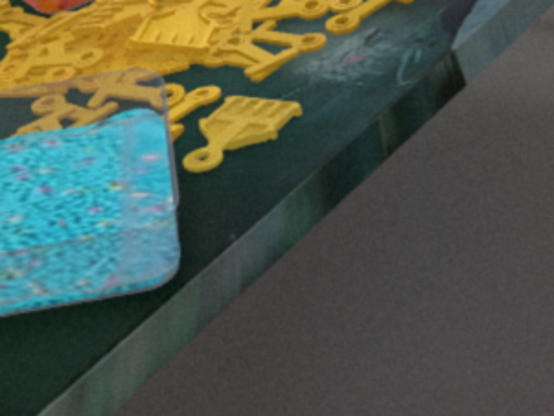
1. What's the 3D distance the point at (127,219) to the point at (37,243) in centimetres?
~4.3cm
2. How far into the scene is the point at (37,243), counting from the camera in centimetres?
~72.5cm
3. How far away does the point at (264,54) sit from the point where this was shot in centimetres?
~87.9cm
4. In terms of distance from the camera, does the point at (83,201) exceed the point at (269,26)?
no
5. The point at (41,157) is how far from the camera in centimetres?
~78.7cm
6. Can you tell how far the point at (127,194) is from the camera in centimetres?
~75.1cm
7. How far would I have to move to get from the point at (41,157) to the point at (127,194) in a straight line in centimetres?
~6.2cm
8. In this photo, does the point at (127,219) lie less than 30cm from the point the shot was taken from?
no
